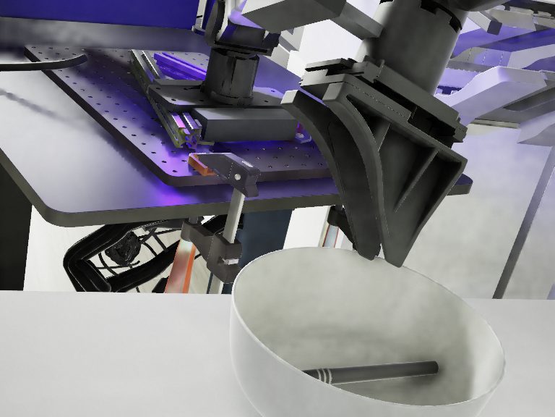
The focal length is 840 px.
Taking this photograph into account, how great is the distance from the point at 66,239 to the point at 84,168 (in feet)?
5.189

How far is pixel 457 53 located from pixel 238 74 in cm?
70.0

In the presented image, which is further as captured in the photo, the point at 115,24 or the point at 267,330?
the point at 115,24

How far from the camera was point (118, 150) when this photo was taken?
0.960 meters

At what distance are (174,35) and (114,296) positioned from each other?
1.002 m

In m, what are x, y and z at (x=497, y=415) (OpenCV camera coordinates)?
(0.149, 0.140, 0.566)

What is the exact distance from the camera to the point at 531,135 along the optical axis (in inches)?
65.49

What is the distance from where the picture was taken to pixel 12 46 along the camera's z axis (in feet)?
4.053

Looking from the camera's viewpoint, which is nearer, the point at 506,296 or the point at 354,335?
the point at 354,335

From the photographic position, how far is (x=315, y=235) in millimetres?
1720

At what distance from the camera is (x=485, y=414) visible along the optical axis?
0.564 meters

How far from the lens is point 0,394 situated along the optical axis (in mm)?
471

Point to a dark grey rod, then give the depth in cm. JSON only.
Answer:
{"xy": [374, 372], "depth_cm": 53.3}

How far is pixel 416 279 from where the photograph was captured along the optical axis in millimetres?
579

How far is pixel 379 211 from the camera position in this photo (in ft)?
1.708

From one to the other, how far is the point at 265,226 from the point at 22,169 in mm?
316

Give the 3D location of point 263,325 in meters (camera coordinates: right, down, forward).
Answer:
(-0.009, 0.079, 0.563)

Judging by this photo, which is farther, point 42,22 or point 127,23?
point 127,23
